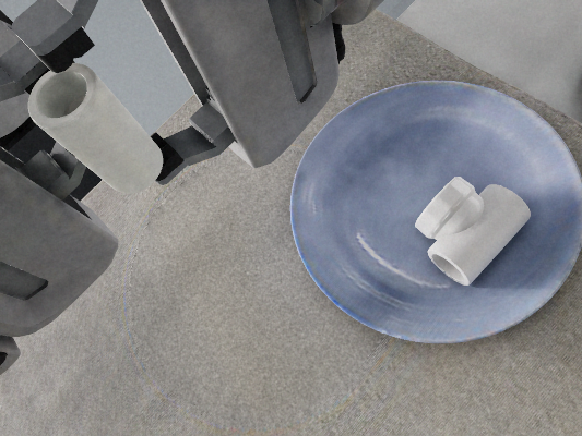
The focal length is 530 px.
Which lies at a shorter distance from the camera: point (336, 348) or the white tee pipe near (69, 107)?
white tee pipe near (69, 107)
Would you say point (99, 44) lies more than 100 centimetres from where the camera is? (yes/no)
yes
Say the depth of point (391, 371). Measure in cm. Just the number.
36.5
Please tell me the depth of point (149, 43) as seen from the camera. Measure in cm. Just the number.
158.0
